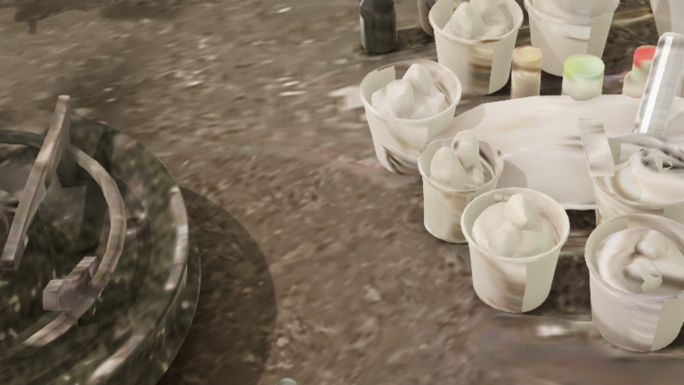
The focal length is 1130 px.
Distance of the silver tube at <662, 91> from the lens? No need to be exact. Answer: About 0.63 m.
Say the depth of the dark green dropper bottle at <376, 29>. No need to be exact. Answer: I'd estimate 0.76 m.
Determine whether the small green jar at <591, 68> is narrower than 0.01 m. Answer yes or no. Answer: no
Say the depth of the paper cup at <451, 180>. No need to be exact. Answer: The depth is 0.60 m.
